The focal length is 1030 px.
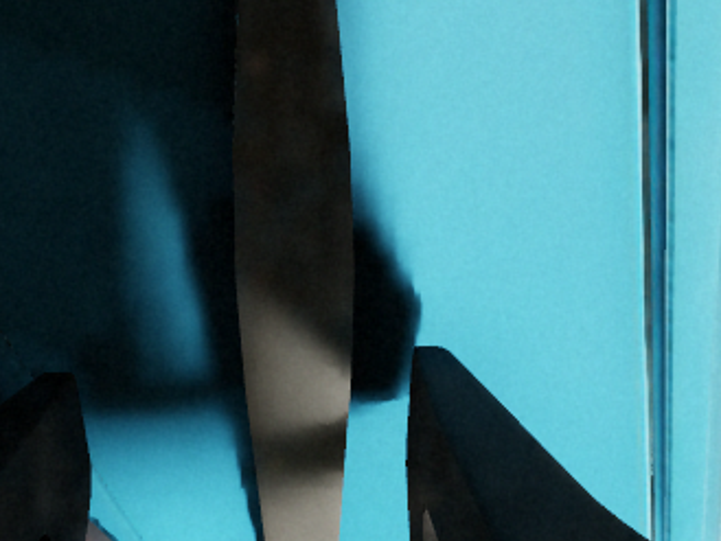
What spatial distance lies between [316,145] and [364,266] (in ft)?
0.086

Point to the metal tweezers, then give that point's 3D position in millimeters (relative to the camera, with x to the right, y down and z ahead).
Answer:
(312, 323), at (-4, 4, 81)

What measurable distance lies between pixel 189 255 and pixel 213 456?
0.094ft

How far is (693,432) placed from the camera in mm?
105

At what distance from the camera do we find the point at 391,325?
0.317 feet

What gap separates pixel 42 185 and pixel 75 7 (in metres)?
0.016

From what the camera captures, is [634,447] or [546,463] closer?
[546,463]

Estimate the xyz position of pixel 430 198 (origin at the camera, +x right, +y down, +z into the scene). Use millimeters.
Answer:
(6, -6, 87)

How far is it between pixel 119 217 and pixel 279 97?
0.089 ft

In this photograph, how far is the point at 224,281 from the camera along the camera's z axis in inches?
3.59

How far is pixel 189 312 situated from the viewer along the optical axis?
9.3 centimetres

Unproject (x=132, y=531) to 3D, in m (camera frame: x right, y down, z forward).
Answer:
(-0.026, 0.030, 0.118)

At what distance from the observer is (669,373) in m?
0.099

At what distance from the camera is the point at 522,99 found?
81 millimetres

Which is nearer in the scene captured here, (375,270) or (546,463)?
(546,463)

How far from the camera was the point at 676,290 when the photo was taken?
90 mm

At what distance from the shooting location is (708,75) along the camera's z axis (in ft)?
0.248
